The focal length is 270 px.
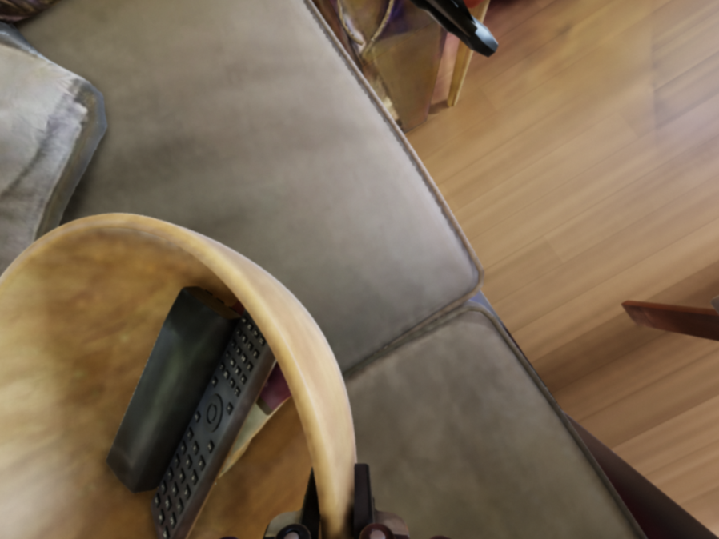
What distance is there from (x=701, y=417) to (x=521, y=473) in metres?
0.762

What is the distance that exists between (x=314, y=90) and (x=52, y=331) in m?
0.308

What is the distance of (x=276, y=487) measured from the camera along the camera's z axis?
226 millimetres

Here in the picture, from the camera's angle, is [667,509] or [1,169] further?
[667,509]

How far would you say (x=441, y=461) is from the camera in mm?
258

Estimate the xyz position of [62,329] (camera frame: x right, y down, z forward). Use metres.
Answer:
(-0.230, 0.046, 0.207)

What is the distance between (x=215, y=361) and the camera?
8.13 inches

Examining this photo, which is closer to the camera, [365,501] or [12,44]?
[365,501]

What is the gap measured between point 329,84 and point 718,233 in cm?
94.0

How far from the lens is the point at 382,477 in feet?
0.883

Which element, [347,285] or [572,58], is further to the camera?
[572,58]

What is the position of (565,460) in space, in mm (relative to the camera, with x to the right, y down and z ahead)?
(180, 167, 250)

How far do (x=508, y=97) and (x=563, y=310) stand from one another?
557 mm

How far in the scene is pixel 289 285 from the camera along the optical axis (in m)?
0.284

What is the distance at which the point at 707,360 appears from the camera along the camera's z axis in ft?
2.137

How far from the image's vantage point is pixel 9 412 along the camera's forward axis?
19.6 cm

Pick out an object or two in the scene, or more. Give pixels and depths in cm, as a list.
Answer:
- black rectangular box (162,417): 20.1 cm
- remote (251,361): 19.0 cm

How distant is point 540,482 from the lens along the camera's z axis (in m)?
0.248
